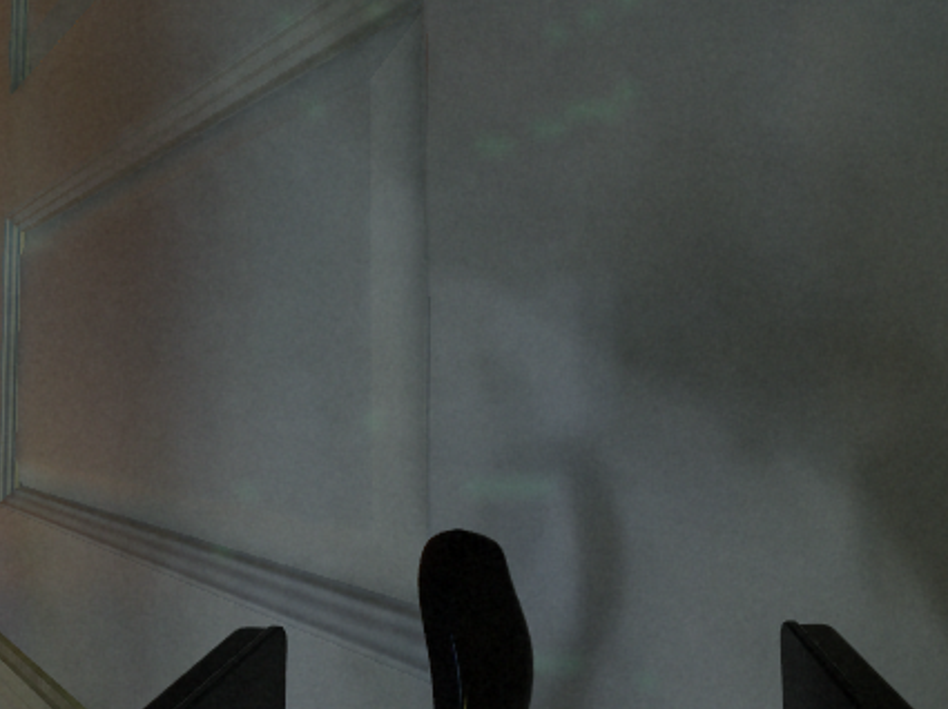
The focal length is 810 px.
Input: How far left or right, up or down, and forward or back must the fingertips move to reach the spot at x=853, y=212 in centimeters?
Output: right 6.3 cm, up 7.8 cm, forward 3.2 cm
